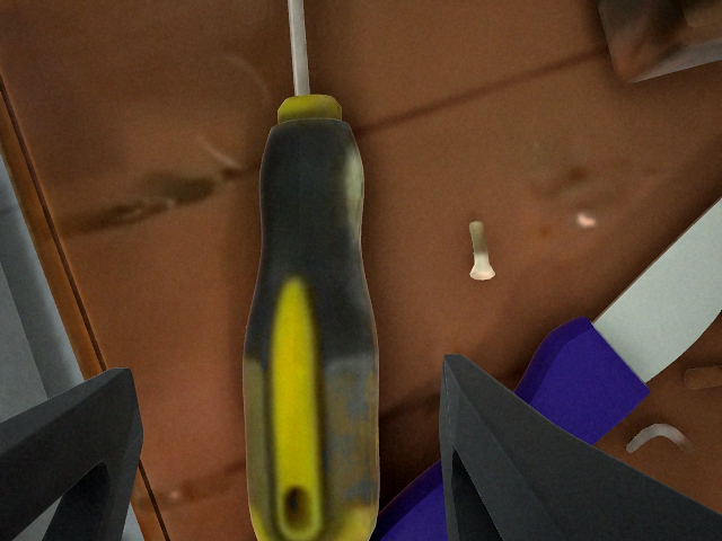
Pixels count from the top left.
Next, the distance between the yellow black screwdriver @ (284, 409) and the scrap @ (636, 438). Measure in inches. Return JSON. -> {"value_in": 3.1}
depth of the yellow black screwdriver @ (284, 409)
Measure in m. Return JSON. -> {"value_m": 0.123}
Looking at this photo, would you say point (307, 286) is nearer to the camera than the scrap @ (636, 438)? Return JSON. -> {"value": true}
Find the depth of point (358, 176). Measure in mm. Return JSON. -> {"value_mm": 134}
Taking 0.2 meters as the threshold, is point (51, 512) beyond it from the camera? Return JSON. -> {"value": true}
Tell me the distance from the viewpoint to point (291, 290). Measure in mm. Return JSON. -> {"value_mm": 126}
